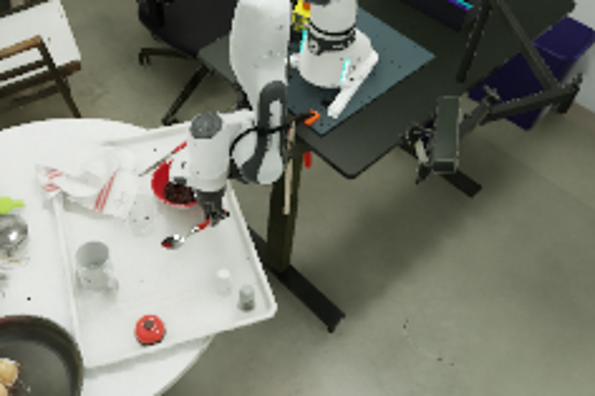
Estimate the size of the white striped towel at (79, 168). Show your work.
Real span ≈ 19.7 cm
Edge pixels: (42, 187), (110, 153)
Apparent span = √((110 - 42)² + (187 - 153)²) = 76 px
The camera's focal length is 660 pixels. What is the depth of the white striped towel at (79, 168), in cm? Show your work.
Distance from the camera = focal length × real span / apparent span = 660 × 19.7 / 76 = 171.1 cm
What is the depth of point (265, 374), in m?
2.189
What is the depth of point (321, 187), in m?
2.708
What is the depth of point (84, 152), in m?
1.754
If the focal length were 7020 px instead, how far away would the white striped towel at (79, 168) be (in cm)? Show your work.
Distance from the camera = focal length × real span / apparent span = 7020 × 19.7 / 76 = 1819.7 cm
